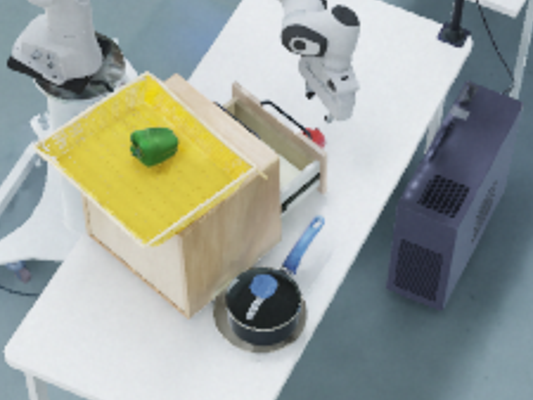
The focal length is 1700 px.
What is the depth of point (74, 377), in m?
3.834
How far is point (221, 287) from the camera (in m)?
3.972
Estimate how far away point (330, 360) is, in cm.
480.5
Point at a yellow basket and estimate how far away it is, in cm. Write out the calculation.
Position in the image: (155, 110)
Edge pixels: (90, 107), (205, 212)
Span in the image = sqrt((205 - 90)^2 + (212 - 107)^2) = 156 px
Physical span: about 35.4 cm
Distance = focal length * physical span / span in the image = 1700 * 35.4 / 156 = 385.8 cm
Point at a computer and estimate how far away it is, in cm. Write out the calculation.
Position in the image: (437, 256)
Edge pixels: (400, 294), (503, 95)
Span in the image = sqrt((503 - 400)^2 + (294 - 95)^2) = 224 px
Physical span: about 64.1 cm
Distance = focal length * physical span / span in the image = 1700 * 64.1 / 224 = 486.5 cm
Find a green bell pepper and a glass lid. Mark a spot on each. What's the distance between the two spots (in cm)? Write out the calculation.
Green bell pepper: pixel (148, 155), depth: about 369.7 cm
Glass lid: pixel (266, 308), depth: about 385.4 cm
Offset across the image: about 40.9 cm
Depth offset = 385.4 - 369.7 = 15.7 cm
Distance = sqrt(offset across the image^2 + depth offset^2) = sqrt(40.9^2 + 15.7^2) = 43.8 cm
